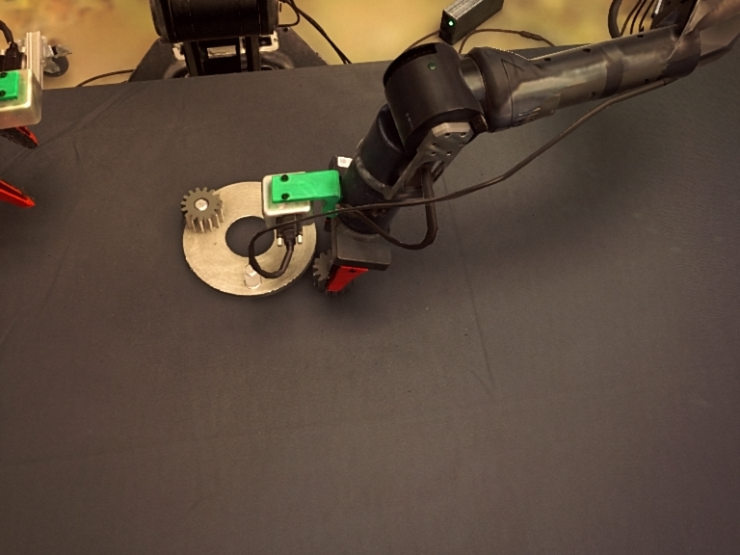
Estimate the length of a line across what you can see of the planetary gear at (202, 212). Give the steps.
True size ≈ 4.5 cm
Edges: (197, 186), (206, 230)
Size in the image = √((206 - 197)² + (230 - 186)²) = 45 px
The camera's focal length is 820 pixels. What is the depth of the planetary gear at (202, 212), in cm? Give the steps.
Depth = focal length × true size / size in the image = 820 × 4.5 / 45 = 82.0 cm
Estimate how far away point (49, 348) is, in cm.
79.4
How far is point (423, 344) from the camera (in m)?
0.814
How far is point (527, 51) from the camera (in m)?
1.007
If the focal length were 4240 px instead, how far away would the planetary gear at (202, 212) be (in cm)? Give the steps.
Depth = focal length × true size / size in the image = 4240 × 4.5 / 45 = 424.0 cm
